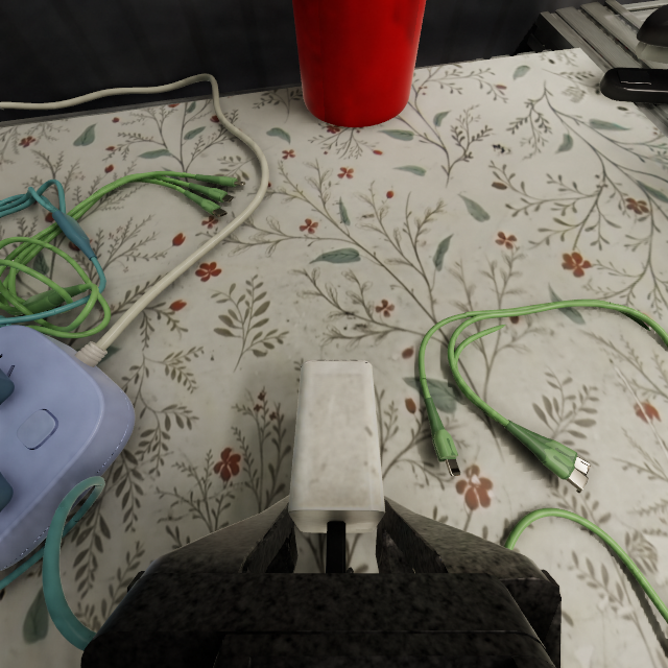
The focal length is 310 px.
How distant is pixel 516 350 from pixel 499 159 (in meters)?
0.170

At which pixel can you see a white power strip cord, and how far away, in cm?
[247,141], 26.1 cm

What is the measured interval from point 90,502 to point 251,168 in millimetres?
251

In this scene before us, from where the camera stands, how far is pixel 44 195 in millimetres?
256

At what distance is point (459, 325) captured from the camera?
0.620 ft

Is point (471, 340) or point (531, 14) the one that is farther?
point (531, 14)

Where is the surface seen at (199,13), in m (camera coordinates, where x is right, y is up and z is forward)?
(-0.134, 0.321, 0.311)

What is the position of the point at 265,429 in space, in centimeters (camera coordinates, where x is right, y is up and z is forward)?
(-3.8, -5.3, 17.2)

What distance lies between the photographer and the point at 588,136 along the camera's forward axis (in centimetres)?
26.3

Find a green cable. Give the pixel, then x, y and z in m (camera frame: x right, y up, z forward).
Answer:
(575,468), at (0.115, -0.064, 0.148)

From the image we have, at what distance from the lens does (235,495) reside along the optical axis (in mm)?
158

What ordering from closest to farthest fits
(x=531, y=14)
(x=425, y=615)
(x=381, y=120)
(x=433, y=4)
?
(x=425, y=615), (x=381, y=120), (x=433, y=4), (x=531, y=14)

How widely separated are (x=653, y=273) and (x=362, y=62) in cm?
25.2

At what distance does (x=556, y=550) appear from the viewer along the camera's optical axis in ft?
0.474

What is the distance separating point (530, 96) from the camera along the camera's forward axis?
11.33 inches

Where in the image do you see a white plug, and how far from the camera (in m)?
(338, 484), 0.100 m

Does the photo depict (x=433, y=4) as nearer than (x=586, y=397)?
No

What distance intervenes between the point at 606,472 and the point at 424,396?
3.77 inches

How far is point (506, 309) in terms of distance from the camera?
0.641ft

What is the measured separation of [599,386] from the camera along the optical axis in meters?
0.175
